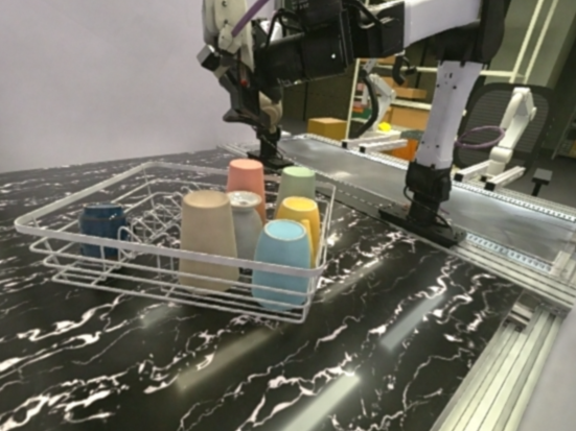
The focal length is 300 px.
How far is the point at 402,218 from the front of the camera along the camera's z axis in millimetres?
692

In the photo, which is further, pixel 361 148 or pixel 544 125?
pixel 544 125

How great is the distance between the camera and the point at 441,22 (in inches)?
17.35

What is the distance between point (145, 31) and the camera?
99.4 cm

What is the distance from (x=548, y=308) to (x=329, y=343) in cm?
41.7

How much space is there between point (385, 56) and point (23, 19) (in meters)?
0.967

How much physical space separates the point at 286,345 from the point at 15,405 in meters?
0.279

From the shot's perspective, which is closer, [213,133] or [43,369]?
[43,369]

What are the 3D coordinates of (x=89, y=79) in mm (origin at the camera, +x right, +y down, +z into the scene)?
(-603, -414, 951)

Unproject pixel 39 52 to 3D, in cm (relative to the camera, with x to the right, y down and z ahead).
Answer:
(-67.8, -44.6, 86.3)

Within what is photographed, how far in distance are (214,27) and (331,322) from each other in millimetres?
392

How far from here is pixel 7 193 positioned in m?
0.743

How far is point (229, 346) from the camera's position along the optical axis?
376mm

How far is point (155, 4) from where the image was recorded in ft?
3.224

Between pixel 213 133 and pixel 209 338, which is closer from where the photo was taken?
pixel 209 338

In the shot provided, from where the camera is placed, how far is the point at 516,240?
26.46 inches

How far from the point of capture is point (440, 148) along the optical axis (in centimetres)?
57.7

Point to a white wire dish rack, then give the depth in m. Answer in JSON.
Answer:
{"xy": [120, 244], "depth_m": 0.368}
